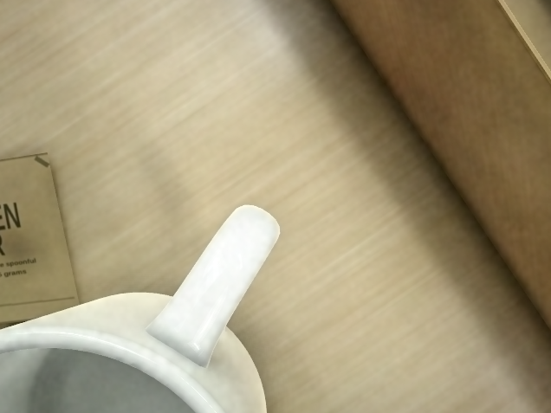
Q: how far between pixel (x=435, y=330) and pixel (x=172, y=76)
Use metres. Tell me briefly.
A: Around 0.122 m.
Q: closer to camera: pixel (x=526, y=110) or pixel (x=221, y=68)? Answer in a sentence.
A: Pixel (x=526, y=110) is closer to the camera.
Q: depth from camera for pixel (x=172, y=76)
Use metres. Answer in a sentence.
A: It's roughly 0.195 m from the lens.
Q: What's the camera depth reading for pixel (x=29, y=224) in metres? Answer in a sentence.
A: It's 0.188 m away.
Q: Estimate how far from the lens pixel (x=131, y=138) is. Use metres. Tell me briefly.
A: Roughly 0.193 m.
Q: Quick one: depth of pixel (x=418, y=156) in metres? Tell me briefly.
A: Roughly 0.195 m.
